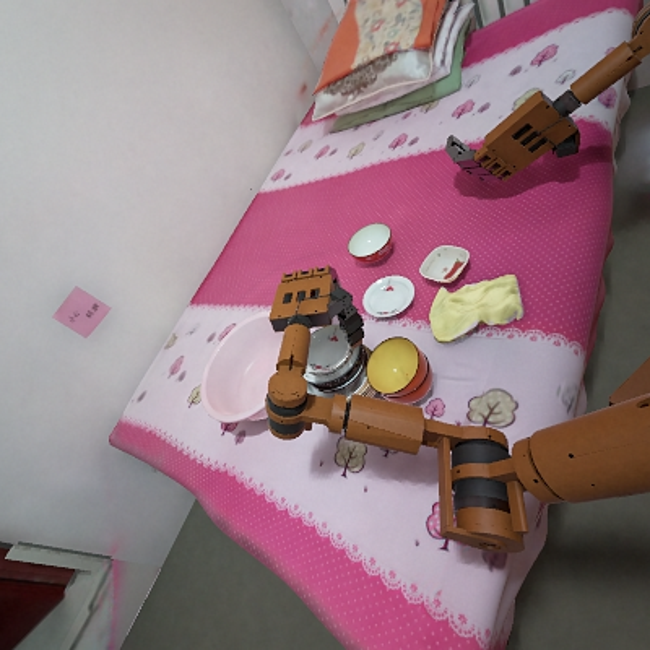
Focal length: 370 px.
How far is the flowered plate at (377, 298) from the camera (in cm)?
100.4
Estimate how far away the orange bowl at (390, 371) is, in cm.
78.2
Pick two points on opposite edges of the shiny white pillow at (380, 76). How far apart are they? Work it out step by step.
Actual size: about 49.2 cm
Edges: (315, 100), (432, 58)
Size in the image = sqrt((432 - 315)^2 + (100 - 58)^2) = 124 px
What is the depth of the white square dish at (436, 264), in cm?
90.7
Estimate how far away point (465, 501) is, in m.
0.47
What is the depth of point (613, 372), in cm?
106.6
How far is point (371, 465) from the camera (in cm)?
77.4
